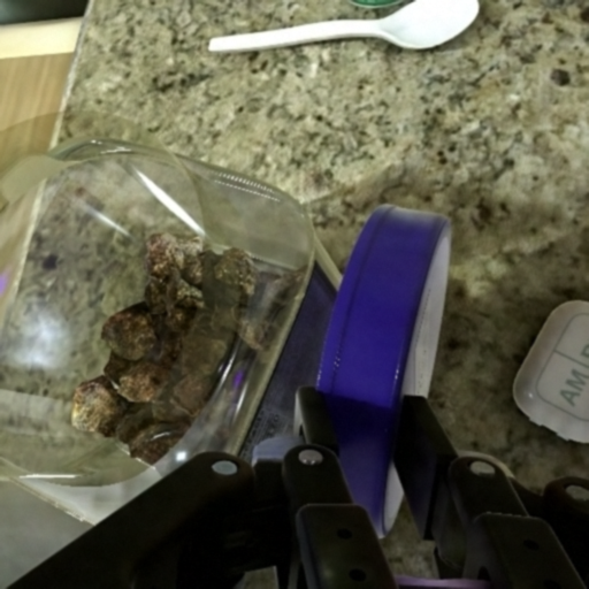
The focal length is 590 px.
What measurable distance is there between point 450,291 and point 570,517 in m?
0.20

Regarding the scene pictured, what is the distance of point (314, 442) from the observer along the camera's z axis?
0.437 feet

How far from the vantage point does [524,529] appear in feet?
0.32

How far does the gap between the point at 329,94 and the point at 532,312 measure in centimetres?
17.5

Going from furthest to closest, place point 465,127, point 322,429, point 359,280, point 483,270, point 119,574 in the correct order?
point 465,127 → point 483,270 → point 359,280 → point 322,429 → point 119,574

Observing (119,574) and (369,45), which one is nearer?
(119,574)

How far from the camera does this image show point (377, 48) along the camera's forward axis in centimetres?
35.7

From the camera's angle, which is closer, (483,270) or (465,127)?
(483,270)

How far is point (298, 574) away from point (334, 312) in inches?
3.13

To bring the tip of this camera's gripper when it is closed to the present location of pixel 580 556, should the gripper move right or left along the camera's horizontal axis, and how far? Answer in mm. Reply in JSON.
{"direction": "right", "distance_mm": 38}

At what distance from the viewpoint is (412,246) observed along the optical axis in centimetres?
17.3

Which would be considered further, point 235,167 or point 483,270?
point 235,167

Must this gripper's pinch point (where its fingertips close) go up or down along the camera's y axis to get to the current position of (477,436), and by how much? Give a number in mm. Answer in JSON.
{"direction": "down", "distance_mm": 31}

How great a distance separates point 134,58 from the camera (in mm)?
410

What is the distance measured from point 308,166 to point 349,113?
0.132 feet

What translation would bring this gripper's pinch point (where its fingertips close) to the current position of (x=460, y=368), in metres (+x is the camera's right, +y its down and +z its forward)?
(0.064, 0.000, 0.121)

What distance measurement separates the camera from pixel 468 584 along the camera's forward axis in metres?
0.09

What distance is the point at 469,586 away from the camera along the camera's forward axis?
0.09 meters

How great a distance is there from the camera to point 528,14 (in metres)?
0.34

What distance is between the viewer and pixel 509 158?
1.031 feet

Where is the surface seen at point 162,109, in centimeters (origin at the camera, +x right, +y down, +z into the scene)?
(-8.7, -12.2, 38.9)

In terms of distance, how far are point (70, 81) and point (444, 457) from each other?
0.40 meters

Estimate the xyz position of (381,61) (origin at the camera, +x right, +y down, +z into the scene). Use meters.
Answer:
(0.052, -0.140, 0.353)

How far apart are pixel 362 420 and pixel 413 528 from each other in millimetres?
144

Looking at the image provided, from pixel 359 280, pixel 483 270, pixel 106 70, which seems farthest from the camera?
pixel 106 70

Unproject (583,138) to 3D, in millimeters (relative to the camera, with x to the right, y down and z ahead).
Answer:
(151, -81, 306)

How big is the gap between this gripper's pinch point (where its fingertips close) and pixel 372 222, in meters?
0.06
